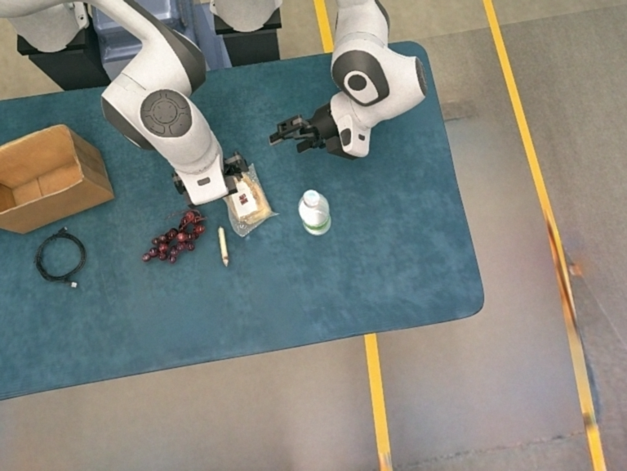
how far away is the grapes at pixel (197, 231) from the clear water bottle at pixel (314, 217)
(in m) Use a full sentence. Measured in 3D, the distance from the clear water bottle at pixel (314, 217) to the grapes at pixel (197, 231) is 0.302 m.
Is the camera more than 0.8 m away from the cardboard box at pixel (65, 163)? Yes
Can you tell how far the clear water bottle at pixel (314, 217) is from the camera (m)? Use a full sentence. The clear water bottle at pixel (314, 217) appears at a camera distance of 0.872 m.
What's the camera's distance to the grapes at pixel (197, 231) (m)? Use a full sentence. Seen from the camera, the grapes at pixel (197, 231) lie at a depth of 1.006 m.
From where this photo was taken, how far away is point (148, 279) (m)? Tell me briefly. Point (148, 279) appears at a camera distance of 1.023 m.
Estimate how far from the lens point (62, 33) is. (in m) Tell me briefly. The distance from the camera to point (62, 33) is 1.085 m.
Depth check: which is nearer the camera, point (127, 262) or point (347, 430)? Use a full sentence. For point (127, 262) versus point (347, 430), closer to the camera is point (127, 262).
